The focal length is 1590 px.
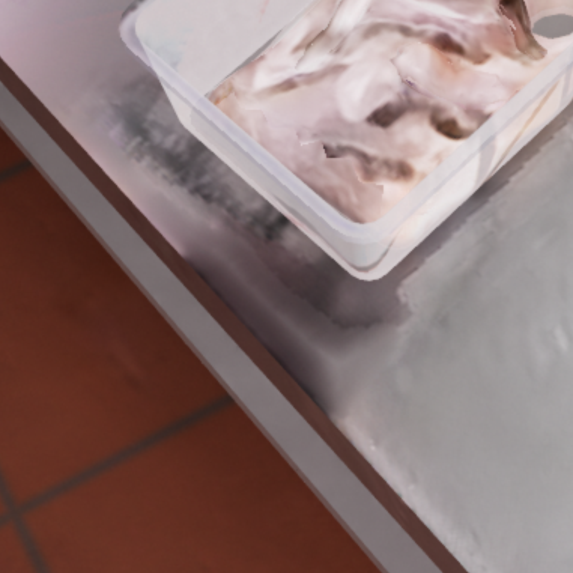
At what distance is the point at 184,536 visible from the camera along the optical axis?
1.315m

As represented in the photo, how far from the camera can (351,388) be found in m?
0.545

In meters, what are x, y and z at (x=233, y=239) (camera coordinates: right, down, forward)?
(-0.019, -0.017, 0.573)

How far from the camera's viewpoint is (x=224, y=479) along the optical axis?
133.3 centimetres

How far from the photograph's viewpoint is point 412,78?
56.2 cm

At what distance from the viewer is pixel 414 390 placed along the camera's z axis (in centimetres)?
54.4

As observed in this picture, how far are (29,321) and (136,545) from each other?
229 millimetres

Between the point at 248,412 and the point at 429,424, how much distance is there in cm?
62.2

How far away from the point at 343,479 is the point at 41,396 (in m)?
0.364

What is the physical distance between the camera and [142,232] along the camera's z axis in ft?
1.987

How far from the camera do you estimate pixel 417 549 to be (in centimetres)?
109.1

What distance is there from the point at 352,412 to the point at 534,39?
0.496ft

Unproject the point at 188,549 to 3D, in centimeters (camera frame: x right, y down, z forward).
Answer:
(-8.0, 21.6, 131.0)

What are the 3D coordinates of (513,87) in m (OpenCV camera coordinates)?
(0.080, -0.070, 0.564)

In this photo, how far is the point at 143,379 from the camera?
4.513 feet

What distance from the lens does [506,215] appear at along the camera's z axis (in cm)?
56.9
